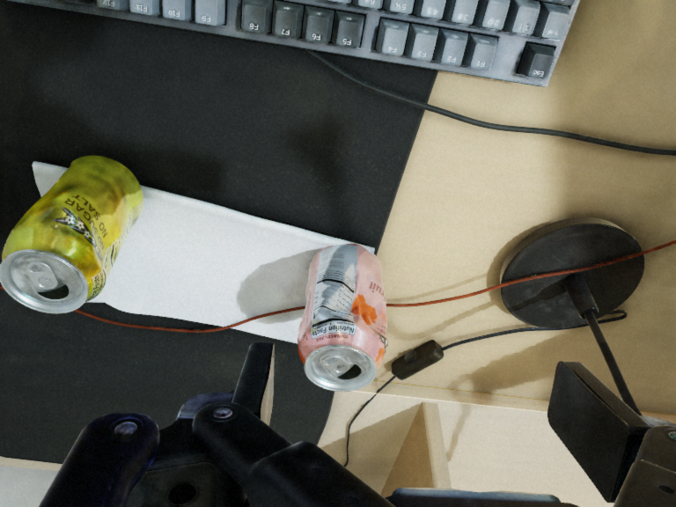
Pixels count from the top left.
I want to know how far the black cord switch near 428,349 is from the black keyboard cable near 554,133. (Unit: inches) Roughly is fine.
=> 10
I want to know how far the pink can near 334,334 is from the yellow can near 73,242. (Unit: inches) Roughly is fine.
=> 7
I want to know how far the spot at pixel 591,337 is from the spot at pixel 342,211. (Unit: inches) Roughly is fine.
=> 12
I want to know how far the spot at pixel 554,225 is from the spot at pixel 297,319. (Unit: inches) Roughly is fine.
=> 10
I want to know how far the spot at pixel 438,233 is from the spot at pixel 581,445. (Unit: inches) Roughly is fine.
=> 13
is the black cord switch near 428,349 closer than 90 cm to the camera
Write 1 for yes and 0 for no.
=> 1
